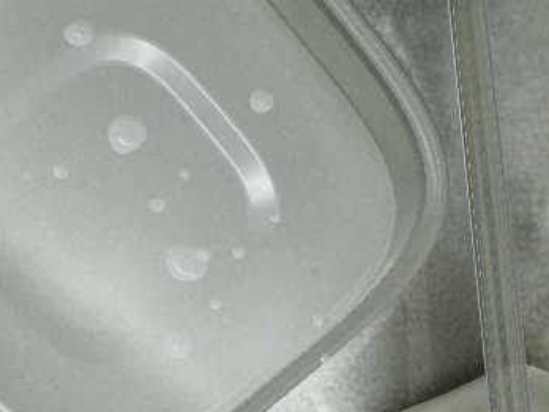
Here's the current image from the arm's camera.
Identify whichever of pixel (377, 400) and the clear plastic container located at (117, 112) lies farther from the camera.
pixel (377, 400)
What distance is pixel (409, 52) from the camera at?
49.2cm
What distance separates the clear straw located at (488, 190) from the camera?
41.6cm
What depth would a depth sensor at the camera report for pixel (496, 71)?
49.4cm
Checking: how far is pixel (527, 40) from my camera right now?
49.3cm
